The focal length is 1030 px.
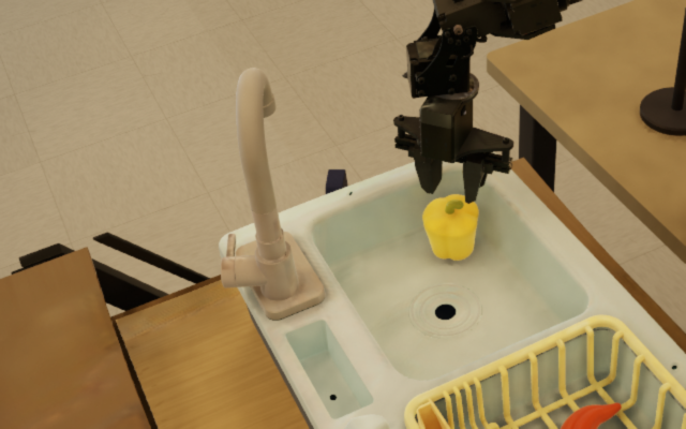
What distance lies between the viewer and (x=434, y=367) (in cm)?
83.5

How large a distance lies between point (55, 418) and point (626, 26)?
819mm

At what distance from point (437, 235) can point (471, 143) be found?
0.10 metres

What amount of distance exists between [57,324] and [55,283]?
0.05 metres

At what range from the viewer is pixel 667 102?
1107 millimetres

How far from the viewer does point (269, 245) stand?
2.546 ft

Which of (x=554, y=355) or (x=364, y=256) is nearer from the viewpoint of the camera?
(x=554, y=355)

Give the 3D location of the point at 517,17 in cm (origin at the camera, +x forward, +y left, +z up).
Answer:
(72.4, -12.2, 13.8)

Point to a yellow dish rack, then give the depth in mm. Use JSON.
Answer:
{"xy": [419, 407], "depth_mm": 729}

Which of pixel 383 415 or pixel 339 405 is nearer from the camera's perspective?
pixel 383 415

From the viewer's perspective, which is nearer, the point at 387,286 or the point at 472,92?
the point at 472,92

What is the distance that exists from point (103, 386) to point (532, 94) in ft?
1.98

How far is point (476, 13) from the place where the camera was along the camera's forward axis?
2.426 ft

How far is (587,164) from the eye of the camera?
3.552 feet

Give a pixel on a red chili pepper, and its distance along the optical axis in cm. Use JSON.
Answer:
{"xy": [573, 420], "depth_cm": 74.0}

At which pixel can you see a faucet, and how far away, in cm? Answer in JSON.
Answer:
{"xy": [283, 267], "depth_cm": 79.1}

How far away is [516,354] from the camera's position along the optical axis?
754 millimetres

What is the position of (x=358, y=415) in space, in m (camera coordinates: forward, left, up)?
(0.737, -0.011, -0.144)

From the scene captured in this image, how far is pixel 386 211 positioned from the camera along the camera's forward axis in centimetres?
92.2

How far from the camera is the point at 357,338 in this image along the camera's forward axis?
78.9cm

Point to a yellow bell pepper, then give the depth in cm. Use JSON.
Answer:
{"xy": [458, 218], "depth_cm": 89.1}
